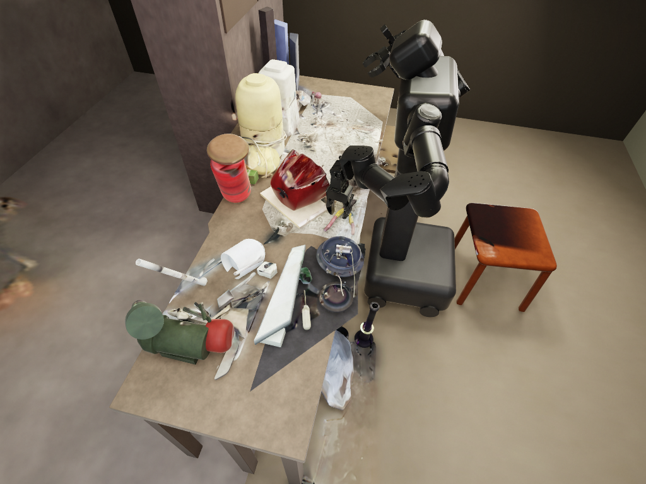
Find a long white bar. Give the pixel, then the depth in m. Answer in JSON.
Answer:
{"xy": [287, 277], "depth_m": 1.247}

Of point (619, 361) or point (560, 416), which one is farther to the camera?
point (619, 361)

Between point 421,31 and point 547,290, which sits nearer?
point 421,31

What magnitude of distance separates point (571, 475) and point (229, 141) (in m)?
1.942

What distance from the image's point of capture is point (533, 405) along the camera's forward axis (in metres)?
1.769

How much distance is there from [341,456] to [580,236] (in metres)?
2.049

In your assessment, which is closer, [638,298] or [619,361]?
[619,361]

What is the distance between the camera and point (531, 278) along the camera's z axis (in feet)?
7.333

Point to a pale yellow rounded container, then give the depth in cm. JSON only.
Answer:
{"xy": [269, 147], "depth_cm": 166.4}

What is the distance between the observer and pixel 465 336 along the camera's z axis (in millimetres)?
1986

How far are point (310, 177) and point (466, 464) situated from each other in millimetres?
1373

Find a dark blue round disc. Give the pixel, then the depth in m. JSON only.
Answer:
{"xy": [351, 259], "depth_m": 1.330}

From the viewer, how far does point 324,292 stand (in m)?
1.257

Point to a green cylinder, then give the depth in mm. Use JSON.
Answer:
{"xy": [204, 336], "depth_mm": 1057}

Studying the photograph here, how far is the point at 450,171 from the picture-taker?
9.365ft

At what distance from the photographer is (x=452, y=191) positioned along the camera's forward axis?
2.710 meters

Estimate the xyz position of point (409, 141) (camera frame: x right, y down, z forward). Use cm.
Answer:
(27.5, -31.9, 119.9)

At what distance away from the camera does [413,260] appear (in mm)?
1983

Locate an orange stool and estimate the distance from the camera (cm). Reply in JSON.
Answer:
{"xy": [523, 230], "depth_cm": 194.1}

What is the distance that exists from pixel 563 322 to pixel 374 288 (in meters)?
1.064

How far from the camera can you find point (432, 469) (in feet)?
5.222

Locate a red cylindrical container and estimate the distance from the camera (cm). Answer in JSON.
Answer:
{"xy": [220, 150], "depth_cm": 133.2}

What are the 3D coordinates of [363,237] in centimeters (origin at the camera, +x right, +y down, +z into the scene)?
(25.6, -2.6, 241.1)
